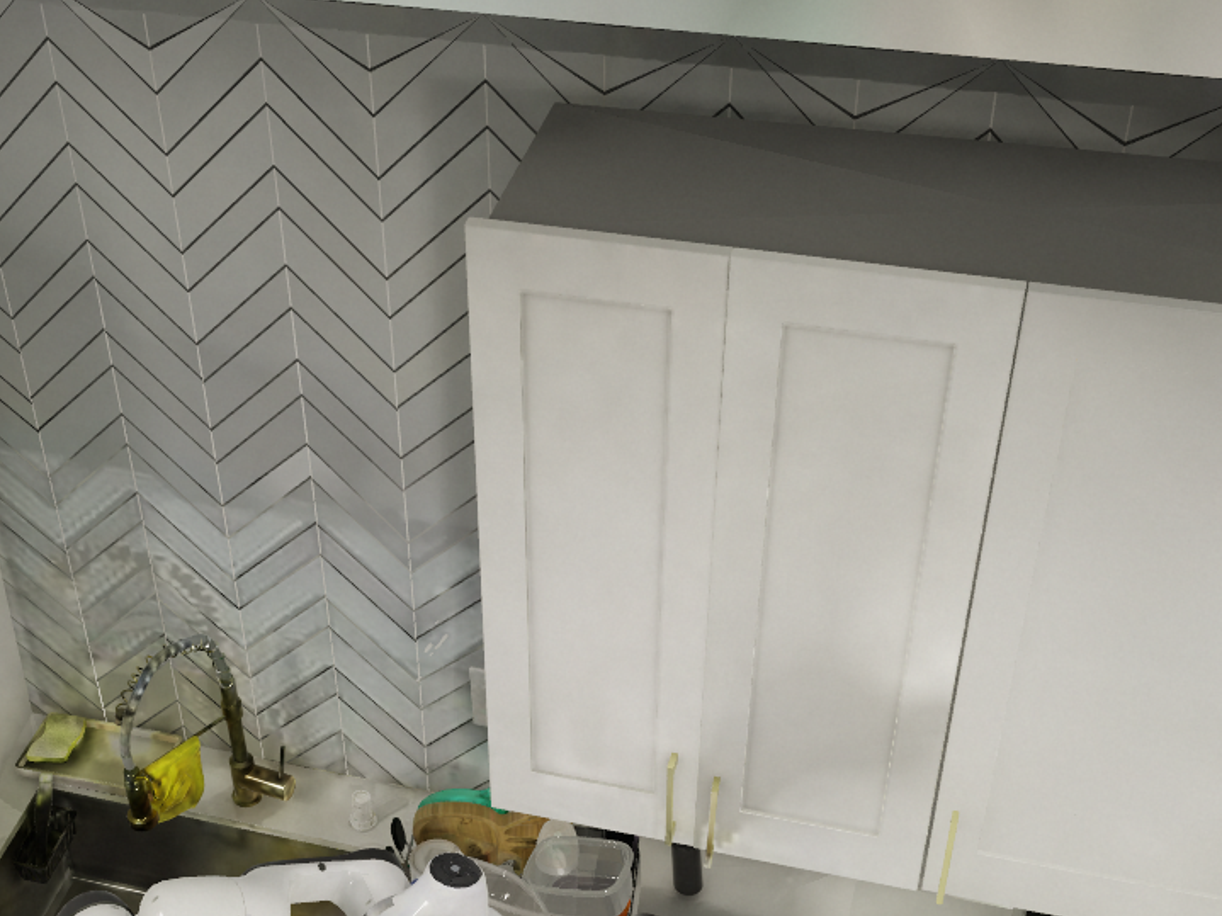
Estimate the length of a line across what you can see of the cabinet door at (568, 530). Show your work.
Physical size ~ 28.7 cm
Edges: (479, 525), (711, 540)
Size in the image = sqrt((711 - 479)**2 + (540 - 525)**2) = 232 px
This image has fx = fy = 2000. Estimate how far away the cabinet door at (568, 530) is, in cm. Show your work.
Depth = focal length * physical size / size in the image = 2000 * 28.7 / 232 = 247.4 cm
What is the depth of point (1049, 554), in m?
2.231
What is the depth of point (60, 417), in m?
3.018
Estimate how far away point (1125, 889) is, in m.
2.528
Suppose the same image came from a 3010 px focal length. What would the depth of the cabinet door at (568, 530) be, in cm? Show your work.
Depth = focal length * physical size / size in the image = 3010 * 28.7 / 232 = 372.4 cm
